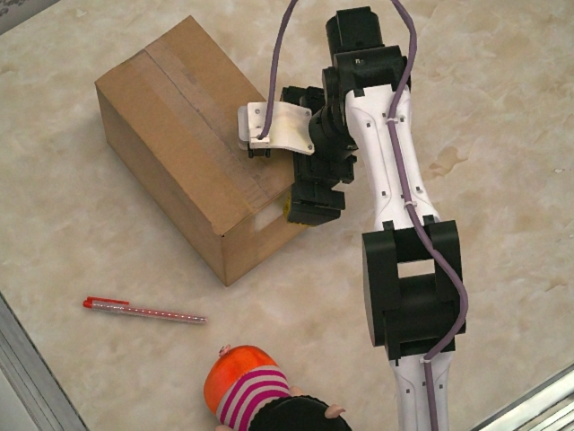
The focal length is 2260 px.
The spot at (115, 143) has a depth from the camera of 2.6 metres.
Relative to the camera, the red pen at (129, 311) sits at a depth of 2.5 metres.
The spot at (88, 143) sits 2.6 metres from the camera.
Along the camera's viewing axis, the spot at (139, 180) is 2.6 metres out.
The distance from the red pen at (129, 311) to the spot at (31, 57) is 0.3 metres.
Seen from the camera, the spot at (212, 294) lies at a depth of 2.6 metres.
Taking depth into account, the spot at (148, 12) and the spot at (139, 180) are 0.2 metres apart.
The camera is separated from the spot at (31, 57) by 2.7 metres.
